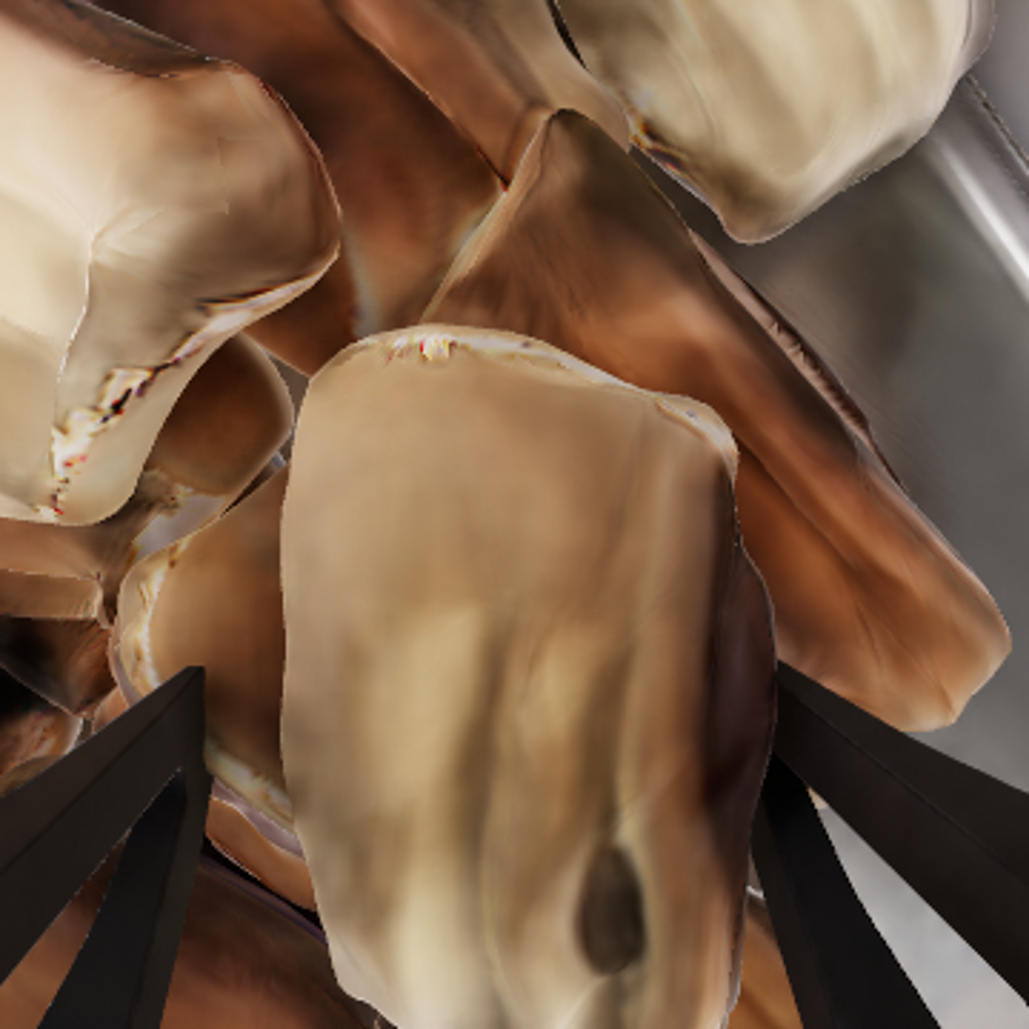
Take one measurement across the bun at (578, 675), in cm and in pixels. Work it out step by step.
Real size ≈ 6.0 cm
Edge pixels: (282, 675), (773, 675)
Apparent size = 773 − 282 = 491 px
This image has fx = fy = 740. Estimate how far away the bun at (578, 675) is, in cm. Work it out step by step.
Depth = focal length × real size ÷ apparent size = 740 × 6.0 ÷ 491 = 9.0 cm
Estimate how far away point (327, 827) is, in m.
0.099
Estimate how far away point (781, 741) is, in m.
0.093
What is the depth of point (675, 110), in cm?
13.9
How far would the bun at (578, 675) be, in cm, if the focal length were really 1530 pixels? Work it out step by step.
Depth = focal length × real size ÷ apparent size = 1530 × 6.0 ÷ 491 = 18.7 cm
